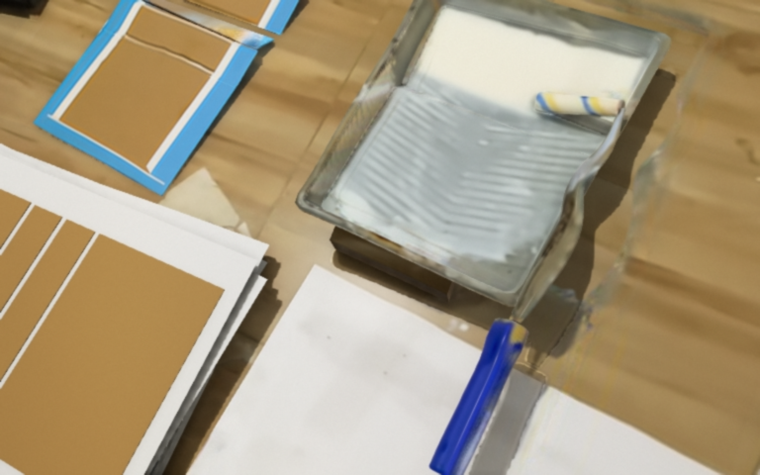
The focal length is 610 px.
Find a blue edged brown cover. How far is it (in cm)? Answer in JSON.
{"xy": [140, 84], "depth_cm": 81.6}
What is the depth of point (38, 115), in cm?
83.2
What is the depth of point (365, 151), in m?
0.667
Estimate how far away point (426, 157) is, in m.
0.662
